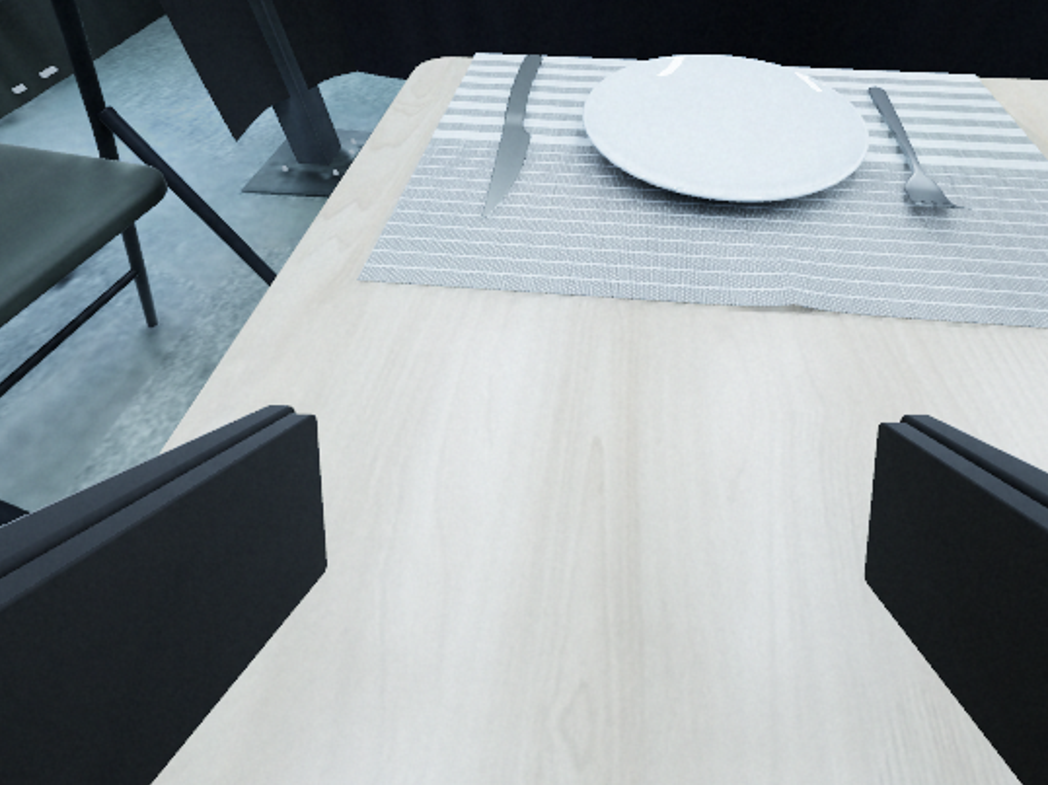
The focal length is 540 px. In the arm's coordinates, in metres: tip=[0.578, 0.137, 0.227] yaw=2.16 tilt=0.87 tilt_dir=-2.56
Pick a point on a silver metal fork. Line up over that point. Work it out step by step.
Silver metal fork: at (926, 187)
Where the gripper would land: (590, 674)
Error right in the picture ≈ 0.221 m
Error up in the picture ≈ 0.280 m
Picture right, in the arm's axes = (cos(yaw), sin(yaw)) = (cos(2.16), sin(2.16)) = (-0.556, 0.831)
Picture up, in the arm's axes = (-sin(yaw), cos(yaw)) = (-0.831, -0.556)
Move = error right × picture right + error up × picture up = 0.221 × (-0.556, 0.831) + 0.280 × (-0.831, -0.556) = (-0.356, 0.028) m
Target = tip + move = (0.578, 0.137) + (-0.356, 0.028) = (0.222, 0.165) m
Length of the move = √((-0.356)² + 0.028²) = 0.357 m
Already lined up (within 0.02 m)? 0.357 ≥ 0.02, so no
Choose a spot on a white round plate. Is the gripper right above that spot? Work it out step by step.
White round plate: at (711, 129)
Where the gripper would land: (590, 674)
Error right in the picture ≈ 0.083 m
Error up in the picture ≈ 0.340 m
Picture right, in the arm's axes = (cos(yaw), sin(yaw)) = (cos(2.16), sin(2.16)) = (-0.556, 0.831)
Picture up, in the arm's axes = (-sin(yaw), cos(yaw)) = (-0.831, -0.556)
Move = error right × picture right + error up × picture up = 0.083 × (-0.556, 0.831) + 0.340 × (-0.831, -0.556) = (-0.329, -0.120) m
Target = tip + move = (0.578, 0.137) + (-0.329, -0.120) = (0.249, 0.017) m
Length of the move = √((-0.329)² + (-0.120)²) = 0.350 m
Lined up (within 0.02 m)? 0.350 ≥ 0.02, so no
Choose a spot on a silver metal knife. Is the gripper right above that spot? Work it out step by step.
Silver metal knife: at (513, 125)
Where the gripper would land: (590, 674)
Error right in the picture ≈ -0.065 m
Error up in the picture ≈ 0.350 m
Picture right, in the arm's axes = (cos(yaw), sin(yaw)) = (cos(2.16), sin(2.16)) = (-0.556, 0.831)
Picture up, in the arm's axes = (-sin(yaw), cos(yaw)) = (-0.831, -0.556)
Move = error right × picture right + error up × picture up = -0.065 × (-0.556, 0.831) + 0.350 × (-0.831, -0.556) = (-0.255, -0.249) m
Target = tip + move = (0.578, 0.137) + (-0.255, -0.249) = (0.323, -0.112) m
Length of the move = √((-0.255)² + (-0.249)²) = 0.356 m
Lined up (within 0.02 m)? 0.356 ≥ 0.02, so no
